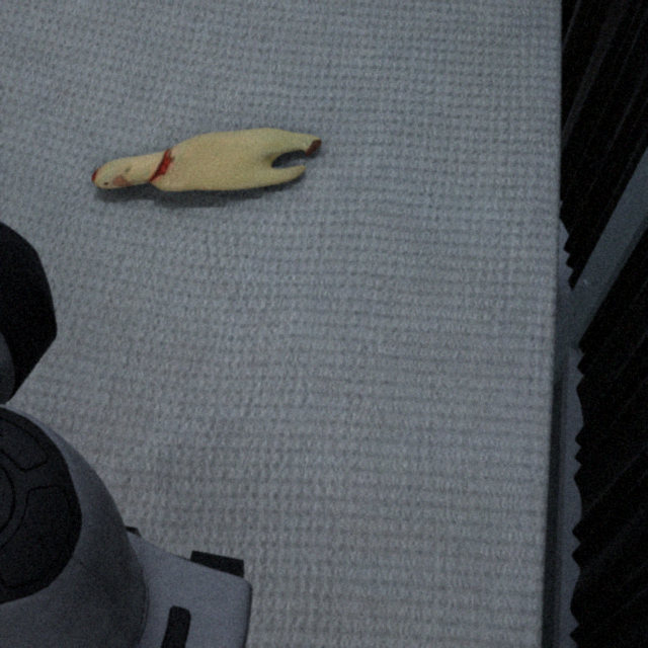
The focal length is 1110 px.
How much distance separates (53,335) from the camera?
0.480m

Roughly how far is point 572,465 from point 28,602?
1.151 m

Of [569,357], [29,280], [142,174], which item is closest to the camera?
[29,280]

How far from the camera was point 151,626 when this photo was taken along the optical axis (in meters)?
0.479

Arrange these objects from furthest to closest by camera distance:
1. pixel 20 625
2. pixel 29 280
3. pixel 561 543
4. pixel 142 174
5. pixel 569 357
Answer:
pixel 569 357 → pixel 561 543 → pixel 142 174 → pixel 29 280 → pixel 20 625

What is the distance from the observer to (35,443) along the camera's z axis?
1.210 ft

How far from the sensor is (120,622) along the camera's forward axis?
44.8 centimetres

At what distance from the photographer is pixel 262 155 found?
884 millimetres

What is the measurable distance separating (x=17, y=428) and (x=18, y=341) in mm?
92

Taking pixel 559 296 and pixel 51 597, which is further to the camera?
pixel 559 296

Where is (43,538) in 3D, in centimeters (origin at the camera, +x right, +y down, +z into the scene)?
(-9.1, 6.9, 35.8)

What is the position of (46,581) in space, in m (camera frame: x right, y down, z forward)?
(-0.090, 0.083, 0.358)

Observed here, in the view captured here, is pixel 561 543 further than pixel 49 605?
Yes

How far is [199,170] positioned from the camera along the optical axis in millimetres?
863

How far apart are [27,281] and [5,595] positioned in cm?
14.6

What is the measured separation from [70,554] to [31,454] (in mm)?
35

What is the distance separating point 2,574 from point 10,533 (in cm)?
1.3

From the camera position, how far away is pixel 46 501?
14.22 inches

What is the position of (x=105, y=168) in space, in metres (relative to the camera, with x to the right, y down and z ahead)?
(-0.171, -0.121, 0.866)

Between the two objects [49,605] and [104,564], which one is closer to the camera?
[49,605]

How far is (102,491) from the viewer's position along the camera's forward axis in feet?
1.286

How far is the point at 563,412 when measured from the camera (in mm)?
1479

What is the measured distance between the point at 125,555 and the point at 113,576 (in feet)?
0.055
